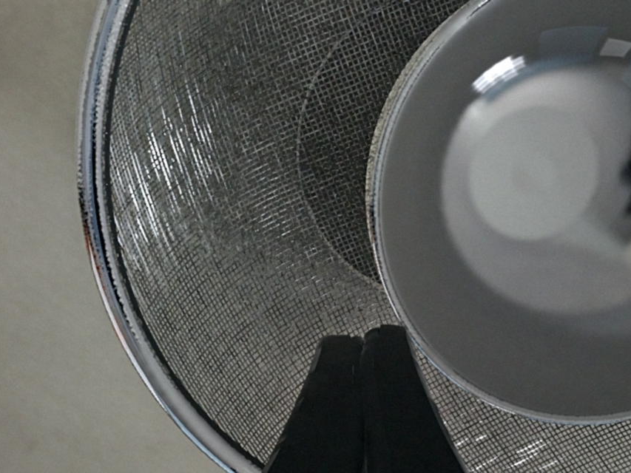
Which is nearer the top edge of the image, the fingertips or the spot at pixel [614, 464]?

the fingertips

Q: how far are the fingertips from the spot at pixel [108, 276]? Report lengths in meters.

about 0.087m

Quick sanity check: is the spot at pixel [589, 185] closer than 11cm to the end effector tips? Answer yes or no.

no

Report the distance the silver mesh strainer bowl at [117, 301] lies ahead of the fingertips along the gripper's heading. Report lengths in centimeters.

about 5.6cm

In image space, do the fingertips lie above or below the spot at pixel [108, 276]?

below

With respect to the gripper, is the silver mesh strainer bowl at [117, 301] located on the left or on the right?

left

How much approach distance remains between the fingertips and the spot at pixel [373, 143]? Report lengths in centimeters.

about 10.0cm

